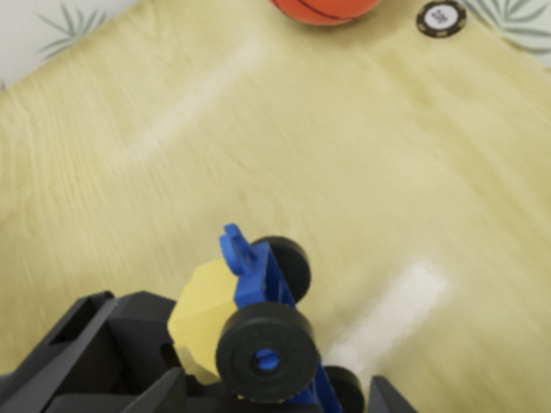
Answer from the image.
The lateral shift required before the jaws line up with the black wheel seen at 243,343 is one centimetre to the left.
